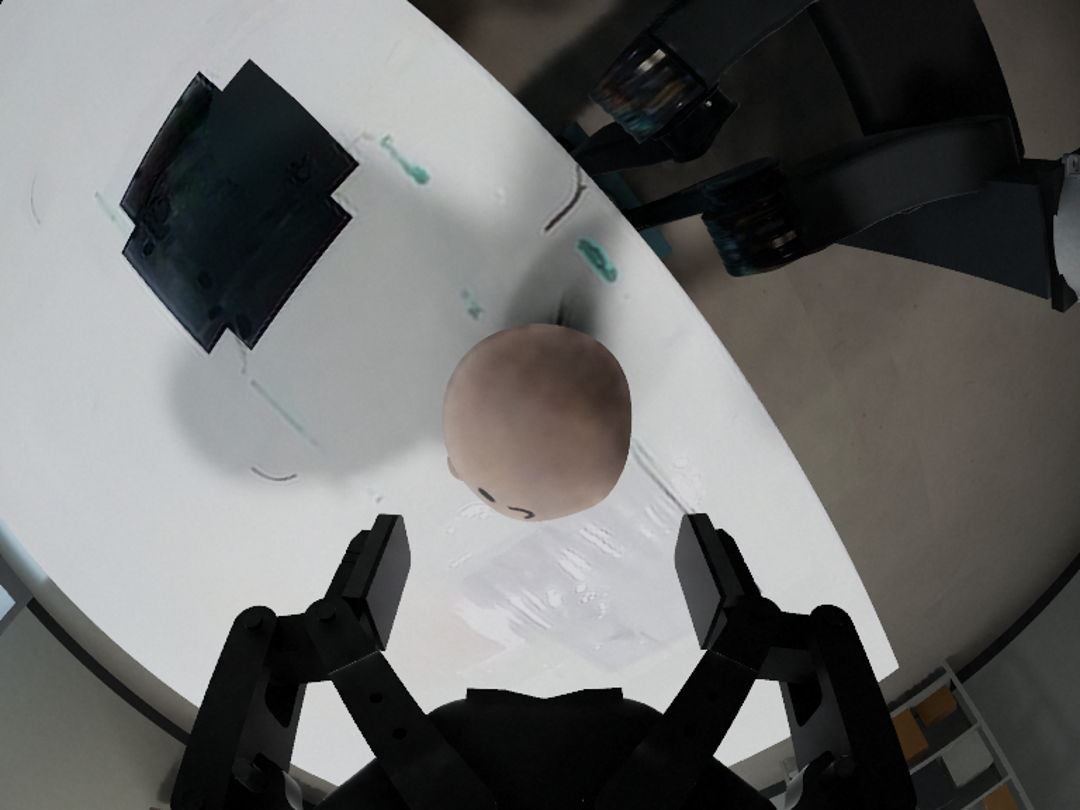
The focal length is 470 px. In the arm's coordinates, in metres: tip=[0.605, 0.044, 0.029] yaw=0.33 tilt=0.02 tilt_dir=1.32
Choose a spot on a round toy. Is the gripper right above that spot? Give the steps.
Round toy: at (560, 400)
Going straight down, the gripper lands at: (541, 464)
Error right in the picture ≈ 0.007 m
Error up in the picture ≈ 0.024 m
Picture right, in the arm's axes = (cos(yaw), sin(yaw)) = (cos(0.33), sin(0.33)) = (0.946, 0.324)
Picture up, in the arm's axes = (-sin(yaw), cos(yaw)) = (-0.324, 0.946)
Move = error right × picture right + error up × picture up = 0.007 × (0.946, 0.324) + 0.024 × (-0.324, 0.946) = (-0.001, 0.025) m
Goal = tip + move = (0.605, 0.044) + (-0.001, 0.025) = (0.604, 0.069) m
Distance to move = √((-0.001)² + 0.025²) = 0.025 m
Lined up (within 0.02 m)? 0.025 ≥ 0.02, so no
